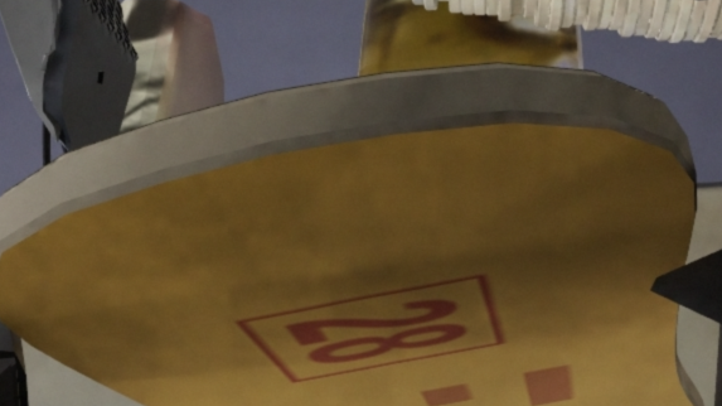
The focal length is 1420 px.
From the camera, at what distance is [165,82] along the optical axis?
56.2cm

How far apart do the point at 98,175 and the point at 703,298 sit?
4.2 cm

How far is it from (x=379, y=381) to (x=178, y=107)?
441mm

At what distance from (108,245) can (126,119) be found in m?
0.451

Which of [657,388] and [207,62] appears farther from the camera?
[207,62]

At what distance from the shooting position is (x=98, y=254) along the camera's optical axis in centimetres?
10.2

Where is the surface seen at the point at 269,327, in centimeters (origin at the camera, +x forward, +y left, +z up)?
(12.4, 0.8, -1.1)

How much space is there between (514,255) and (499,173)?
0.061 feet

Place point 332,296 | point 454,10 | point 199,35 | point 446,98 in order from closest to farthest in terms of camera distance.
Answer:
point 446,98 < point 332,296 < point 454,10 < point 199,35

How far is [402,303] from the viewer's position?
124mm

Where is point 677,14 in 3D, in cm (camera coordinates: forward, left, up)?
(51.3, -11.4, 6.8)

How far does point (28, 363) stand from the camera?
37.3 cm

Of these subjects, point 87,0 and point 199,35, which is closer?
point 87,0

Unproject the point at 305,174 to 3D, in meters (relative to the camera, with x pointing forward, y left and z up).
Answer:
(0.094, 0.004, 0.002)

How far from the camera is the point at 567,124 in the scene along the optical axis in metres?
0.093

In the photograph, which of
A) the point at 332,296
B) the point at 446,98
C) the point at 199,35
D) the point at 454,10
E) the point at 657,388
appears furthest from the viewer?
the point at 199,35

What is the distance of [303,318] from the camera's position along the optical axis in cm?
12.3

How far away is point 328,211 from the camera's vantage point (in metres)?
0.101

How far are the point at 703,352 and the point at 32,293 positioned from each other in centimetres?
28.2

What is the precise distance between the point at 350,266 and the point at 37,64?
78mm

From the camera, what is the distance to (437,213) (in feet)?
0.342

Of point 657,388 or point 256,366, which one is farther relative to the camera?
point 657,388

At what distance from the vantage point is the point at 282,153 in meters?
0.090
